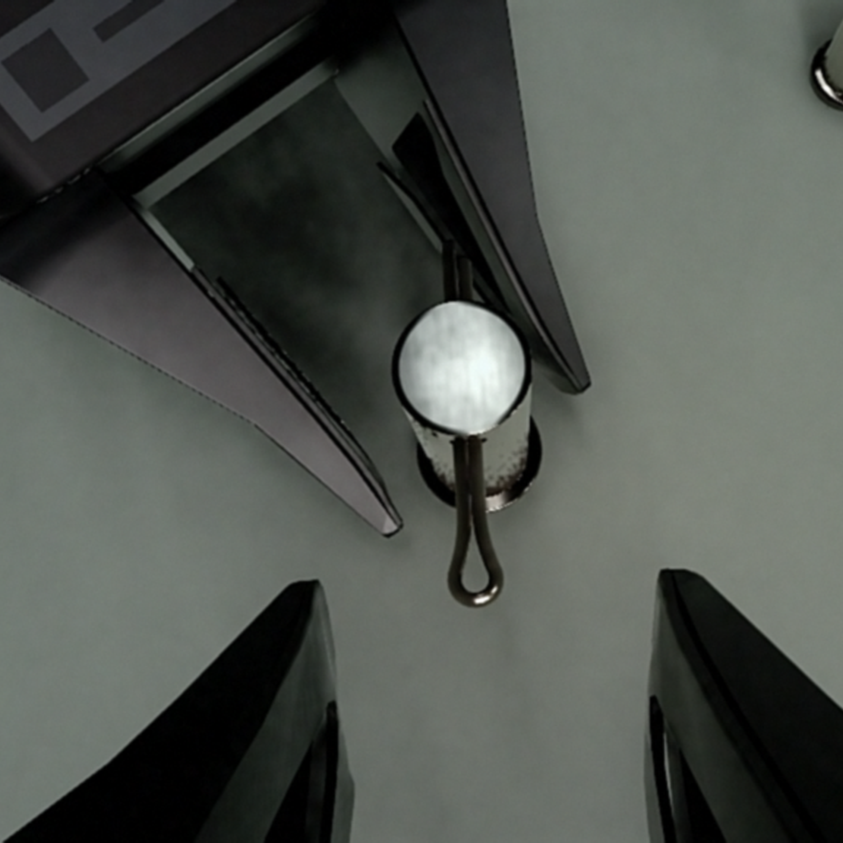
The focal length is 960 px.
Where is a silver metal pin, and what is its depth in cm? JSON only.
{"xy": [479, 382], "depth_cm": 13.3}
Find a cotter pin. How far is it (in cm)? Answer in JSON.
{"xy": [473, 457], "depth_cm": 13.5}
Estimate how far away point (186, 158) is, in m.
0.18
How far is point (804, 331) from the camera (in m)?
0.20
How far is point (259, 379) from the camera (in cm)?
15.1
